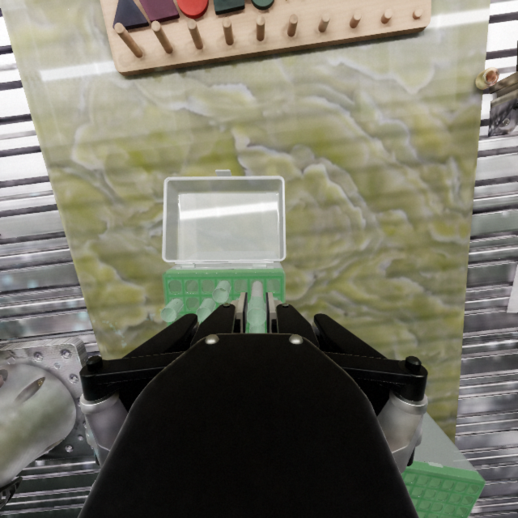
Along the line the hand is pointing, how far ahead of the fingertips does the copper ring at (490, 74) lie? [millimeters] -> Approximately 183 millimeters.
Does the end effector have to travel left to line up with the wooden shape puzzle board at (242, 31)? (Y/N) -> Y
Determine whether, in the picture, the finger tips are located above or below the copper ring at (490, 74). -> In the picture, the finger tips are below the copper ring at (490, 74).
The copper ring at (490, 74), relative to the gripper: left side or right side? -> For the copper ring at (490, 74), it's right.
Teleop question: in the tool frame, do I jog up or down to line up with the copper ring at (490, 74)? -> The gripper should go up.
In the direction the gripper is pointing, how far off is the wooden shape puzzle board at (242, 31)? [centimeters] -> 17.8 centimeters or so.
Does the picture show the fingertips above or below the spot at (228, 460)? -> In the picture, the fingertips are above the spot at (228, 460).
